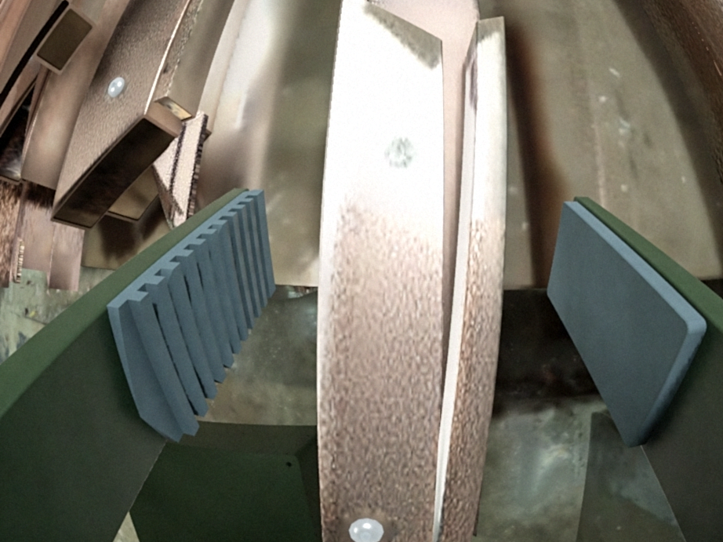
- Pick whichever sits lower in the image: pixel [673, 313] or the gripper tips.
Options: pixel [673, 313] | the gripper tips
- pixel [673, 313]
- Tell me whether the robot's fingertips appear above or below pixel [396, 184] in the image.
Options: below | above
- below
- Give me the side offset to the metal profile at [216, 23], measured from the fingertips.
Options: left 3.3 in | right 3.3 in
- left 3.3 in
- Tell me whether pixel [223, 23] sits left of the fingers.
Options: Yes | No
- Yes
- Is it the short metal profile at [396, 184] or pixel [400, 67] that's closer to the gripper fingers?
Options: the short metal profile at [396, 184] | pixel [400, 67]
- the short metal profile at [396, 184]
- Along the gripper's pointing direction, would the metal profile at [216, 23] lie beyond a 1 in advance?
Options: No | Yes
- Yes
